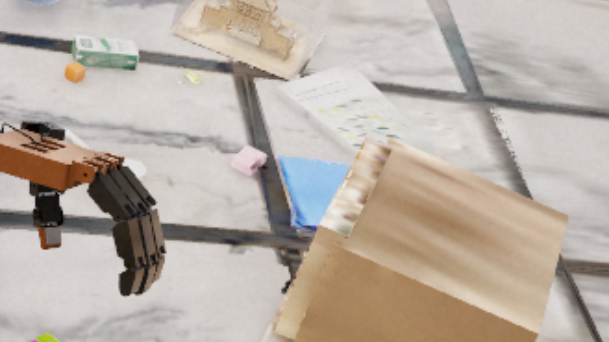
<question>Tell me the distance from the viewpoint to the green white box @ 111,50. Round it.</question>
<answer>Approx. 2.9 m</answer>
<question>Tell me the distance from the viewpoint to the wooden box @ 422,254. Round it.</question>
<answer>Approx. 2.3 m</answer>
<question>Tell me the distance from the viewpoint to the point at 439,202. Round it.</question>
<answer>Approx. 2.4 m</answer>
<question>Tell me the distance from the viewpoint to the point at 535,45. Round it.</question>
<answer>Approx. 3.5 m</answer>
